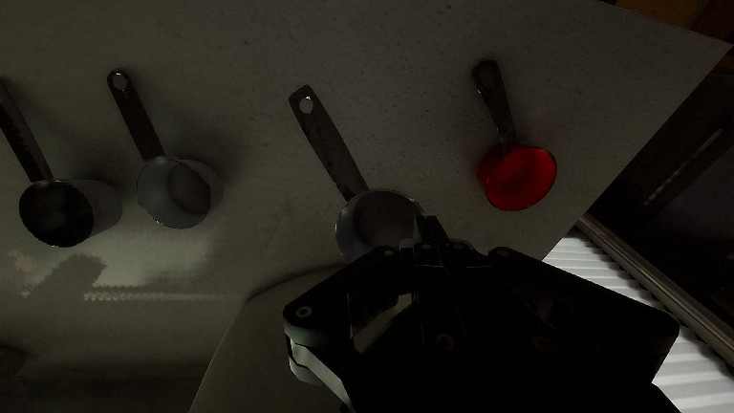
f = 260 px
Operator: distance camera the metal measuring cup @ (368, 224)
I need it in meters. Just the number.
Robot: 0.198
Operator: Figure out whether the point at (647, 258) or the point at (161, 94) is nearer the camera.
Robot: point at (161, 94)
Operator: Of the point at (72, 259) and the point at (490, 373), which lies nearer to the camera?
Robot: point at (490, 373)
